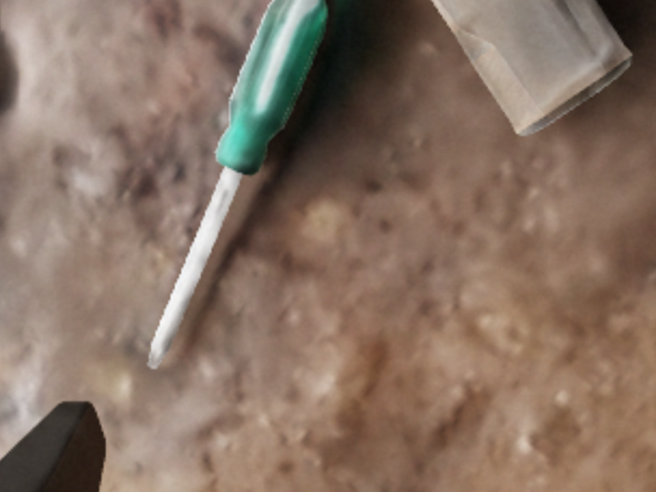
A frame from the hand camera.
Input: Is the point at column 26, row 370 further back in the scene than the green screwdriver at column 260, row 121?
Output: Yes
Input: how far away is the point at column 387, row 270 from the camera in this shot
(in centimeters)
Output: 28.2
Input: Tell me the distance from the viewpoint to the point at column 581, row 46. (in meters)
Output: 0.220
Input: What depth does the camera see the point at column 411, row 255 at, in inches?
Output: 11.0
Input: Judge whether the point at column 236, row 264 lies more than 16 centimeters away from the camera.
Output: Yes
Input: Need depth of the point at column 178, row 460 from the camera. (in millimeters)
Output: 310
